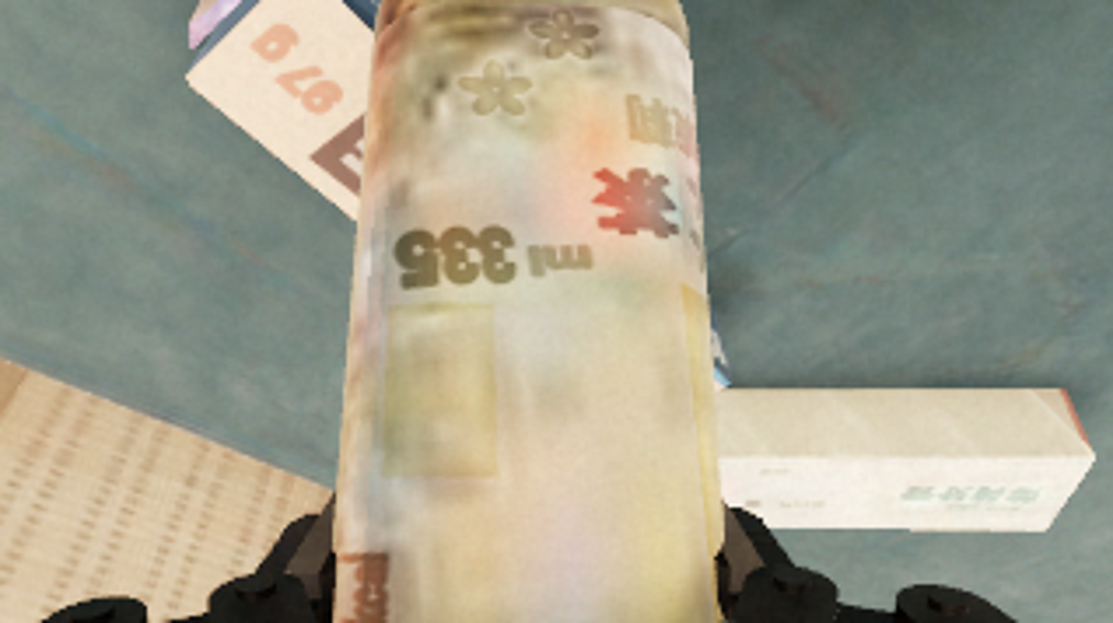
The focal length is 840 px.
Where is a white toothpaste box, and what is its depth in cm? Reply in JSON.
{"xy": [1016, 446], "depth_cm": 36.3}
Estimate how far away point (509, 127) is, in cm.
13.4
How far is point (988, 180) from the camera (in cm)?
30.3
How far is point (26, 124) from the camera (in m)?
0.302
